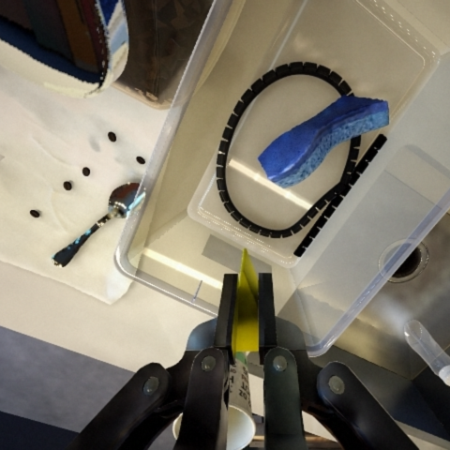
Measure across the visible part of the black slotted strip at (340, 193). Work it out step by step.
Actual span ≈ 16.7 cm
Edges: (296, 255), (384, 135)
Apparent span = √((384 - 296)² + (255 - 135)²) = 149 px
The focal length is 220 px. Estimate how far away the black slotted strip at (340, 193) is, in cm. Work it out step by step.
Depth = focal length × actual span / apparent span = 220 × 16.7 / 149 = 24.7 cm
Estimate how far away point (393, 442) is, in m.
0.062
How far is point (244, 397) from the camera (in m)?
0.240
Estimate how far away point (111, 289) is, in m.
0.295
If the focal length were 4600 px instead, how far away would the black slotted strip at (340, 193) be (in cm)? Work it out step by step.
Depth = focal length × actual span / apparent span = 4600 × 16.7 / 149 = 515.6 cm
